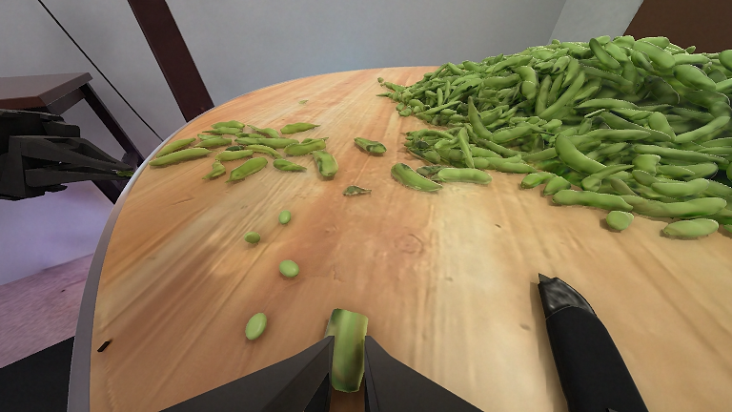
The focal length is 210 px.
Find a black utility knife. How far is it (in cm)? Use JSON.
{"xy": [572, 325], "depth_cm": 9.6}
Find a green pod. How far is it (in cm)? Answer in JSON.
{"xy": [346, 378], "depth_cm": 8.4}
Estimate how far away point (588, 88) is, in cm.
23.4
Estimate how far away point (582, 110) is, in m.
0.23
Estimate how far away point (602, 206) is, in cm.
17.4
